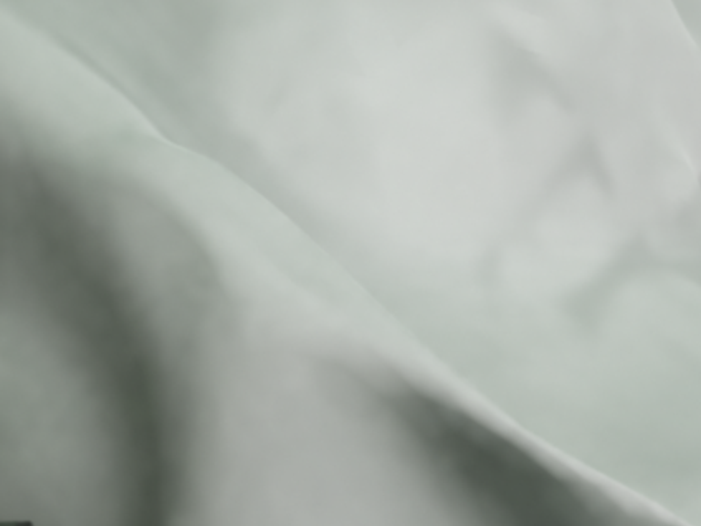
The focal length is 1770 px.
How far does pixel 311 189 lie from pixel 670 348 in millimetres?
48

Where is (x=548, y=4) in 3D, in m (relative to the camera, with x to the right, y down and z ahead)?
(0.025, -0.033, 0.230)

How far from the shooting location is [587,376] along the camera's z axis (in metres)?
0.20

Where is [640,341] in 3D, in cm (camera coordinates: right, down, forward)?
(3.5, 1.0, 21.9)

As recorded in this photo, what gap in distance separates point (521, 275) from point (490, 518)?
57mm

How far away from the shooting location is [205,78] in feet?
0.74

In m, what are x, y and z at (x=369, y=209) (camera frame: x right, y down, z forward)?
(0.002, -0.007, 0.218)

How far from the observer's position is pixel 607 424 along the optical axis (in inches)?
7.54

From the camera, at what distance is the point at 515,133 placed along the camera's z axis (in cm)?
22.8

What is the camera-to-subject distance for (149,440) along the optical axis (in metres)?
0.19

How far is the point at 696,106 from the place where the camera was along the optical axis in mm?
274

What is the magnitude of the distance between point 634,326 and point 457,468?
0.06m

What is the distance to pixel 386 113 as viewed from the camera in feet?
0.72

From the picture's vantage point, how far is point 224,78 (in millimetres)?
224

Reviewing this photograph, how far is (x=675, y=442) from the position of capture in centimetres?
18.7
